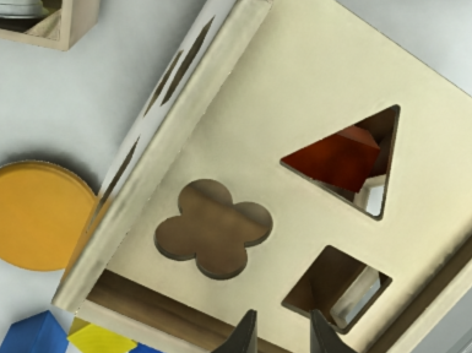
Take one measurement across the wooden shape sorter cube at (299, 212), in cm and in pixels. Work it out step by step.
Physical size ~ 15.4 cm
Edge pixels: (138, 116), (454, 304)
Size in pixels = sqrt((454 - 138)**2 + (304 - 116)**2) = 368 px
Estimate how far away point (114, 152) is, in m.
0.34
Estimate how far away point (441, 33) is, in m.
0.32
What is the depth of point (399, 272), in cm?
23.1
